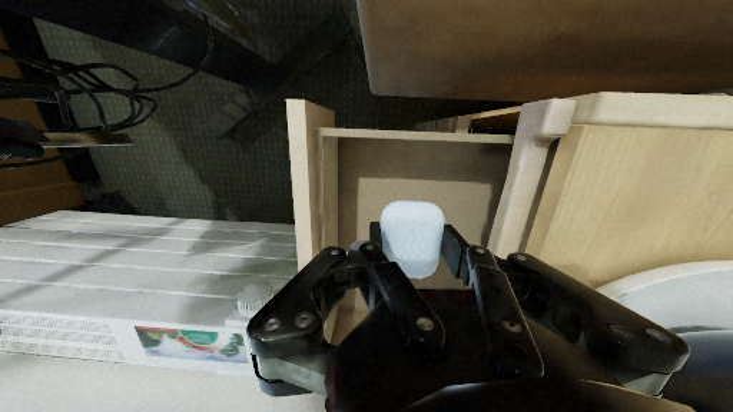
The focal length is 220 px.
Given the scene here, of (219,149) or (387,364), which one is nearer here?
(387,364)

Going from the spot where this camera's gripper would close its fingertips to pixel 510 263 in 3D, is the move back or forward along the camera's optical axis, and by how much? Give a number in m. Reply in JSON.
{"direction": "back", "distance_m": 0.057}

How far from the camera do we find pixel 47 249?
594 millimetres

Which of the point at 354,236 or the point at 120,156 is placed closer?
the point at 354,236

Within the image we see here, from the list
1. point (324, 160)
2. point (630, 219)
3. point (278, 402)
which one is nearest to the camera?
point (630, 219)

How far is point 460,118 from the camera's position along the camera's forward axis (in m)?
0.327

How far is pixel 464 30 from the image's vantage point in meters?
0.246

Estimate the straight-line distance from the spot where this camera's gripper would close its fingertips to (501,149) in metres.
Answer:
0.243

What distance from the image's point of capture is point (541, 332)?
0.073 metres

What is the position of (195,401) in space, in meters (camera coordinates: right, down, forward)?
(-0.304, 0.347, 0.391)

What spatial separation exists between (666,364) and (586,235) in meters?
0.129

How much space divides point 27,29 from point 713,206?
1677 millimetres

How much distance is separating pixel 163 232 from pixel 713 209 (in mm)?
1057

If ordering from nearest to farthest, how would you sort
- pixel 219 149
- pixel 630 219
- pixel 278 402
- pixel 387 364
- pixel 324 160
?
1. pixel 387 364
2. pixel 630 219
3. pixel 324 160
4. pixel 278 402
5. pixel 219 149

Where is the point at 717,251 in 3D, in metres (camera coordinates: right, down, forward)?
(0.261, 0.033, 0.163)

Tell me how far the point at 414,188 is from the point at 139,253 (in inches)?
29.38

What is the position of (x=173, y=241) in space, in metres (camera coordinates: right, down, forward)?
(-0.578, 0.105, 0.661)

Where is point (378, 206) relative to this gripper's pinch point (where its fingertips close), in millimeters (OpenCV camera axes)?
(-13, -19, 185)

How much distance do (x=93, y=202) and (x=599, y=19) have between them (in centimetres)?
168.5

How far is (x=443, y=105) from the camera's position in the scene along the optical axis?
2.617 ft

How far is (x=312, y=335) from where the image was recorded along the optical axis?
6.8 centimetres

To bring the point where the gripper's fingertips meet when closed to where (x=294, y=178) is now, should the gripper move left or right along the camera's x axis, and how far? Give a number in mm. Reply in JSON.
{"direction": "left", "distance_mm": 108}

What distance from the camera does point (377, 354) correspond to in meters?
0.064

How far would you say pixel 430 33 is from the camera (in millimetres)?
257

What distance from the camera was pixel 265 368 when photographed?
7.0cm

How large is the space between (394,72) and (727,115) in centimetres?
40.1

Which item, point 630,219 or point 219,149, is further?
point 219,149
